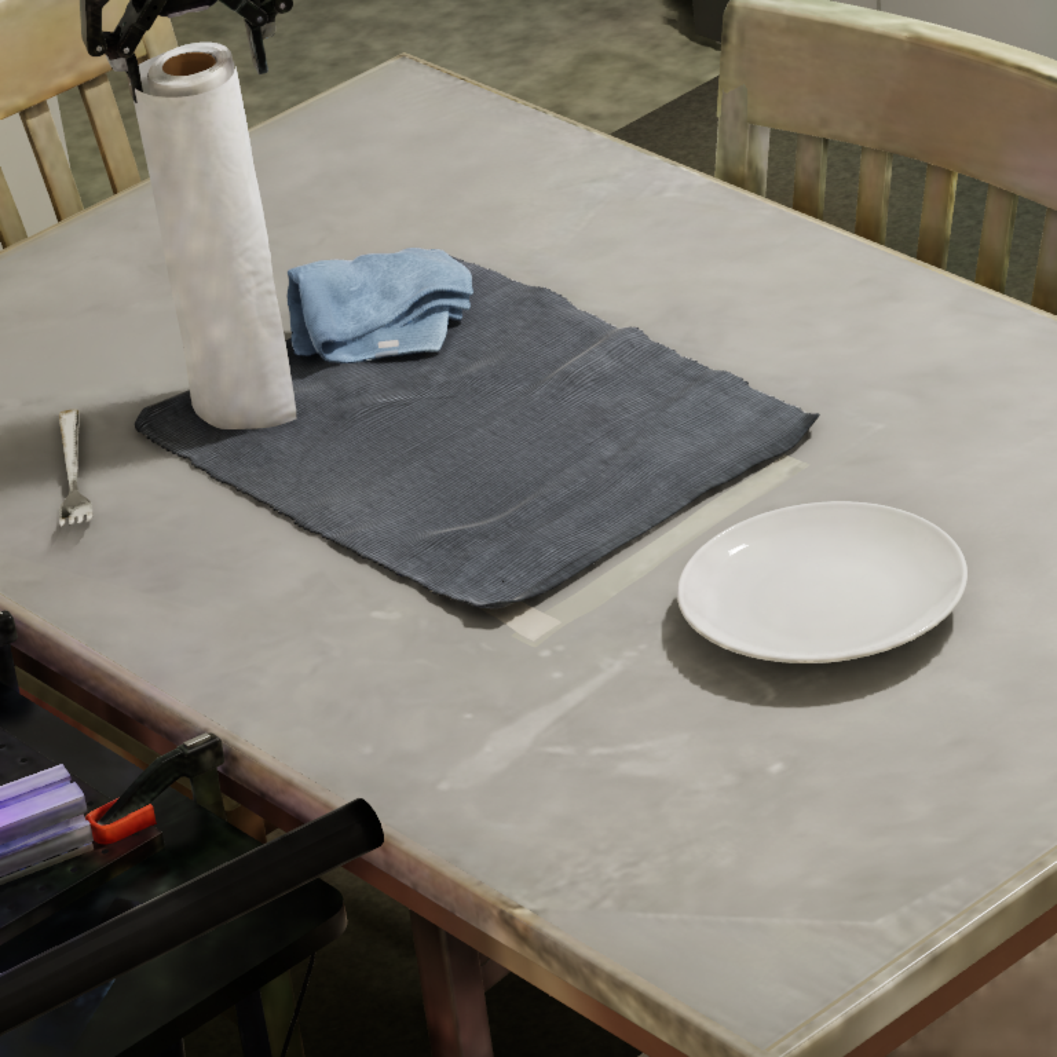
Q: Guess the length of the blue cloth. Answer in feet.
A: approximately 0.5 feet
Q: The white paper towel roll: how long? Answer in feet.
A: approximately 1.0 feet
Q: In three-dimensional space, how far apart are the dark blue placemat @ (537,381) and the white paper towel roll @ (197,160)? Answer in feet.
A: approximately 1.0 feet
